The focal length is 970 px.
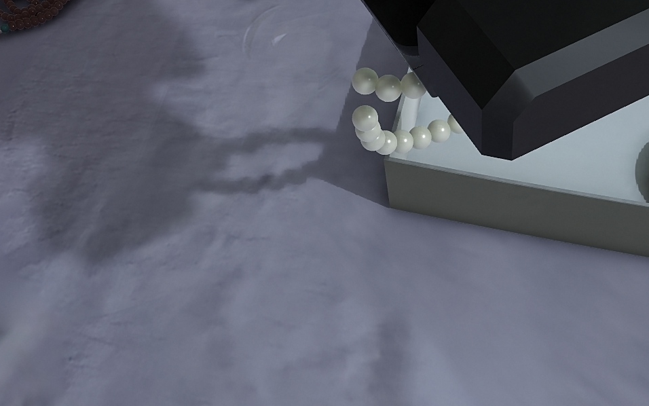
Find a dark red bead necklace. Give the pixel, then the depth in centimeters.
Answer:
[32,11], 57.4 centimeters

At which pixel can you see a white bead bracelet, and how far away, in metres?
[417,141], 0.405 metres

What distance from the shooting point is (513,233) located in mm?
462

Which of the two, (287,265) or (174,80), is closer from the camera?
(287,265)

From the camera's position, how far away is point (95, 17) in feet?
1.884

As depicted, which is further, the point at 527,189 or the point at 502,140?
the point at 527,189

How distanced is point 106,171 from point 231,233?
0.263 feet

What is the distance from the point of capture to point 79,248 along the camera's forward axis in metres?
0.476

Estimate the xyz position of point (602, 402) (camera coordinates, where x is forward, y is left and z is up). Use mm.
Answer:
(408, -118, -84)

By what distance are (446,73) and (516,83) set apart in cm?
2.3

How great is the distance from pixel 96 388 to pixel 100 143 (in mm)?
144

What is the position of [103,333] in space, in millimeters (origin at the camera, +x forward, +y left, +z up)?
(447, 102, -60)

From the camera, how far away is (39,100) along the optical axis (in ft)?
1.764

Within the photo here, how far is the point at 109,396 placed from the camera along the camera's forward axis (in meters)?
0.427

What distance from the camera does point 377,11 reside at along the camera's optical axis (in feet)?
0.946

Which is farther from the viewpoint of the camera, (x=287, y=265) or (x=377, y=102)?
(x=377, y=102)

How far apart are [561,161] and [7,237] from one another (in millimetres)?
279

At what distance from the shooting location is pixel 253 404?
42.0 centimetres

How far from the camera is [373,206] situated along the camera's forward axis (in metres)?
0.478
